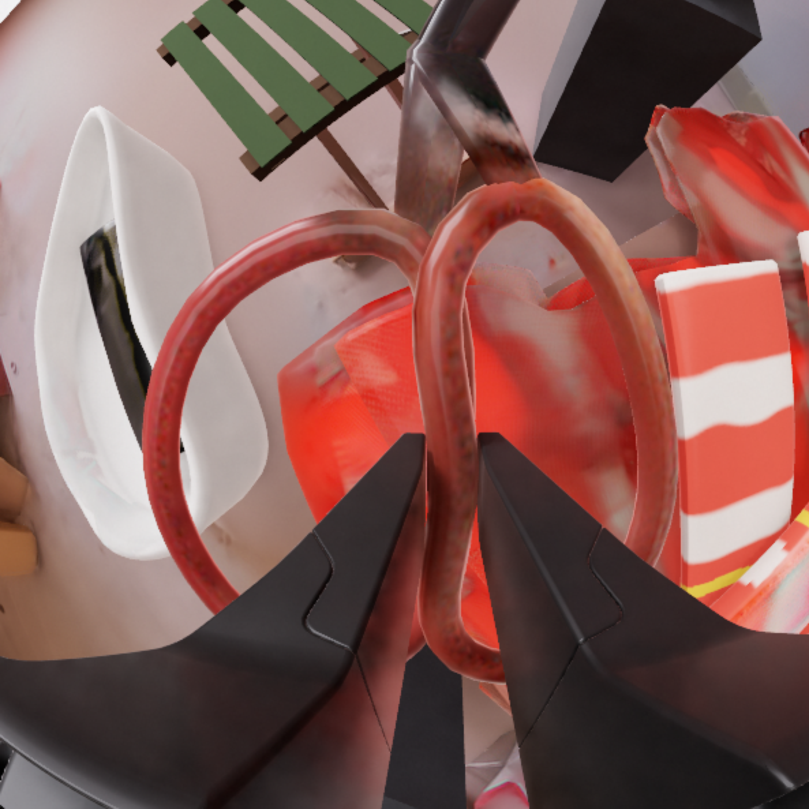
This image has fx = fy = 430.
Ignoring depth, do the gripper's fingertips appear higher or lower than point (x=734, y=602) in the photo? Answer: higher
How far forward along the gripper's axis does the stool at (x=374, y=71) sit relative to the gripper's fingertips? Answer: about 35.6 centimeters
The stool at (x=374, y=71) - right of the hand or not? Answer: no
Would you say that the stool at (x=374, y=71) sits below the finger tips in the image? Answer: no
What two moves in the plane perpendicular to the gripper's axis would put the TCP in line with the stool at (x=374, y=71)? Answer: 6.0 centimeters to the left / 16.5 centimeters up
